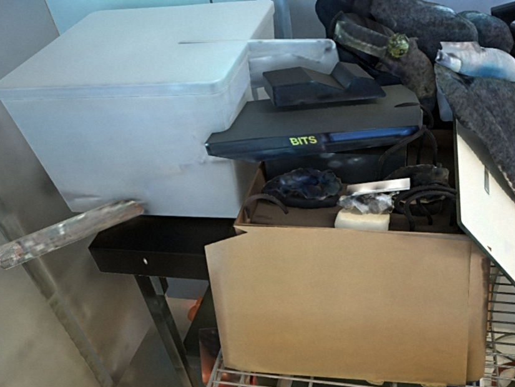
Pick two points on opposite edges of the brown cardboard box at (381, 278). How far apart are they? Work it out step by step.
True size ≈ 37.9 cm
Opposite edges: (207, 261), (489, 290)
Size in the image = √((489 − 207)² + (290 − 261)²) = 283 px
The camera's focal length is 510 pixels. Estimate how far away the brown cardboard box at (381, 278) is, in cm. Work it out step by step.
Distance = focal length × true size / size in the image = 510 × 37.9 / 283 = 68.3 cm
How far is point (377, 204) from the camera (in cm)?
67.9
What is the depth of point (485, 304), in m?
0.65
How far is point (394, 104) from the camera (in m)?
0.75
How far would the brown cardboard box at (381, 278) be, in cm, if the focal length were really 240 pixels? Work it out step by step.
Distance = focal length × true size / size in the image = 240 × 37.9 / 283 = 32.1 cm
